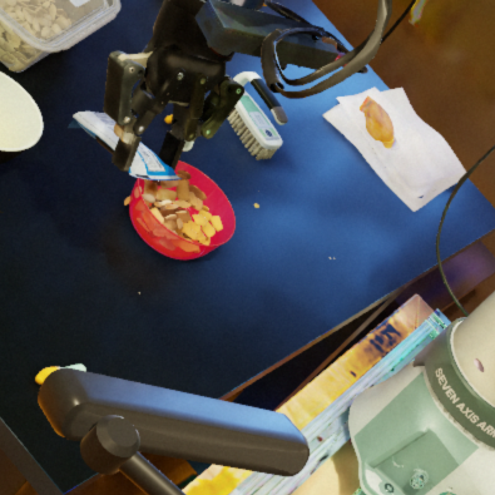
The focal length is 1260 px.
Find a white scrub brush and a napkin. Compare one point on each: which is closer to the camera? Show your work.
White scrub brush: pixel (263, 148), depth ≈ 155.9 cm
Napkin: pixel (439, 171), depth ≈ 183.4 cm
Comparison: 155.9 < 183.4
Closer: white scrub brush
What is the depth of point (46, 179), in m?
1.305
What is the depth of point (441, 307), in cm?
216.8
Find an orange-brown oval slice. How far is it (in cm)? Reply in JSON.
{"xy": [385, 125], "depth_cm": 180.2}
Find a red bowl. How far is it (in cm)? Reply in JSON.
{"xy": [184, 250], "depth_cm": 132.6}
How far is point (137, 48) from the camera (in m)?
1.557
